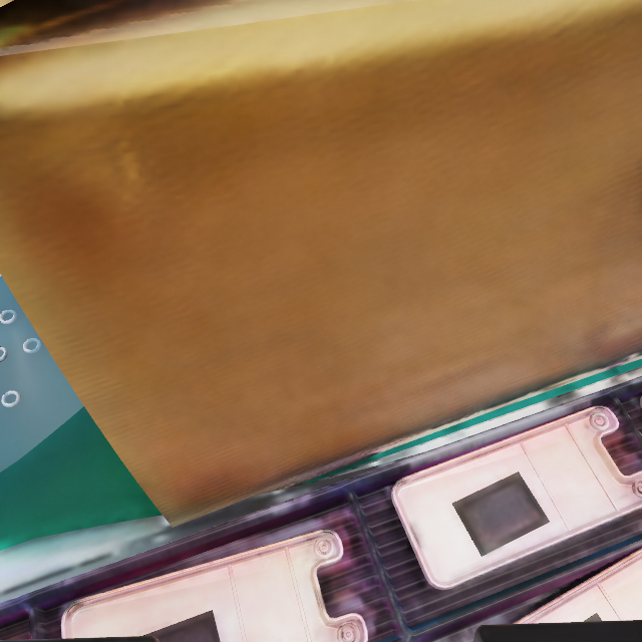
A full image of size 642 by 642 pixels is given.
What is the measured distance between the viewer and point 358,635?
22.5cm

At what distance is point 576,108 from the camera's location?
13.8 centimetres

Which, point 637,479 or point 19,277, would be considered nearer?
point 19,277

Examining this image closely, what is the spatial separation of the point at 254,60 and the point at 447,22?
3.4 centimetres

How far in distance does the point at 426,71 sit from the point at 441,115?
0.041ft

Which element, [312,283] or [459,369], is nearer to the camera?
[312,283]

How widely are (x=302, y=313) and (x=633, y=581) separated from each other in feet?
0.57

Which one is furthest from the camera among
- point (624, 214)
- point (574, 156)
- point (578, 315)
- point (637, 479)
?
point (637, 479)

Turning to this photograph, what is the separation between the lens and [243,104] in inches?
4.19

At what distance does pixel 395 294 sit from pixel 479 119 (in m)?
0.06

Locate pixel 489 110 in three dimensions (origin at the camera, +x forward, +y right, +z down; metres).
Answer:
(0.129, 0.034, -0.042)

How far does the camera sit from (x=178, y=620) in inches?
8.98

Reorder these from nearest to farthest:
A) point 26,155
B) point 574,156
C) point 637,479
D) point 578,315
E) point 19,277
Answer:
point 26,155
point 19,277
point 574,156
point 578,315
point 637,479

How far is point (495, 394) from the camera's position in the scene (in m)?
0.28

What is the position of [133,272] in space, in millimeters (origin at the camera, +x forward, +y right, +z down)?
(131, -38, -10)

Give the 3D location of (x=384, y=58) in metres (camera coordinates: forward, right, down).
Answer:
(0.109, 0.011, -0.045)

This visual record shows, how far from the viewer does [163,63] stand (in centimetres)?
9.5

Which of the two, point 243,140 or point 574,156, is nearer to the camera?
point 243,140

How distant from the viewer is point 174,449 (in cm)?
20.3

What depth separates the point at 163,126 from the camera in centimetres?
10.4

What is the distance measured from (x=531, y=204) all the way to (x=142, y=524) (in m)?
0.19

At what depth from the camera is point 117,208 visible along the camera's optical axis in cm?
11.5

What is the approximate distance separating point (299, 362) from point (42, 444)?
0.508ft
